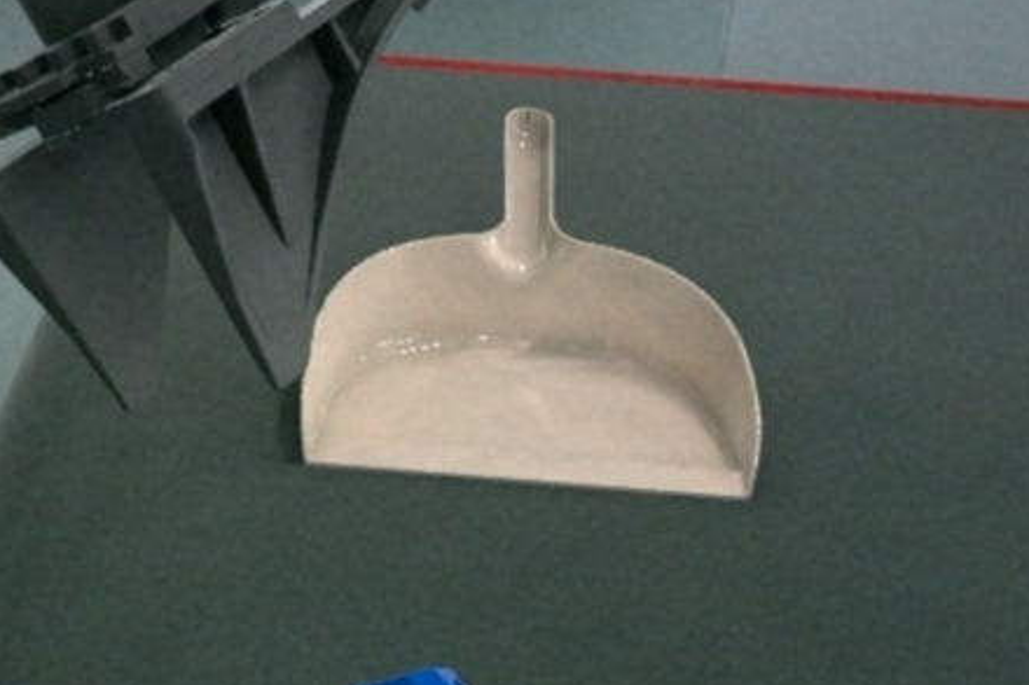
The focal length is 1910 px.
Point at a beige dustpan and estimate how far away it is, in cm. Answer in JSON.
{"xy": [461, 358], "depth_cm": 106.8}
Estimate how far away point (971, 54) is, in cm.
157.8
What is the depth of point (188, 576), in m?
0.865
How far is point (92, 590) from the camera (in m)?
0.858
